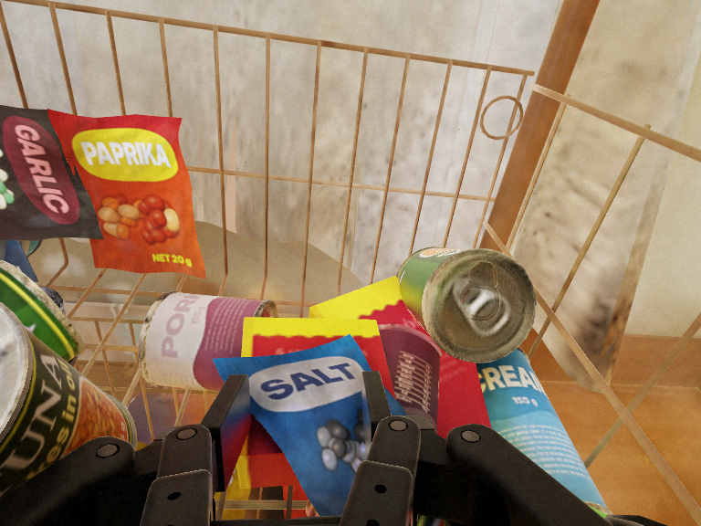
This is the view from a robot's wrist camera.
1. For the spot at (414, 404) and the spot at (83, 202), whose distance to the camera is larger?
spot at (83, 202)
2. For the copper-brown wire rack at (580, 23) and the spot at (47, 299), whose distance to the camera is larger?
copper-brown wire rack at (580, 23)
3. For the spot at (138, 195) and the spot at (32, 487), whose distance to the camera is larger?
spot at (138, 195)
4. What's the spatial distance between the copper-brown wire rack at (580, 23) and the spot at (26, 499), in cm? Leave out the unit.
31
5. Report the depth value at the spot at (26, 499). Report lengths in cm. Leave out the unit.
8
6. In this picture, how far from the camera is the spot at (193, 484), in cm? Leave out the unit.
8
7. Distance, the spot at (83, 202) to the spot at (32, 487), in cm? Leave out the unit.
17
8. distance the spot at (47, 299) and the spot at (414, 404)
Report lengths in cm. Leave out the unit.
16
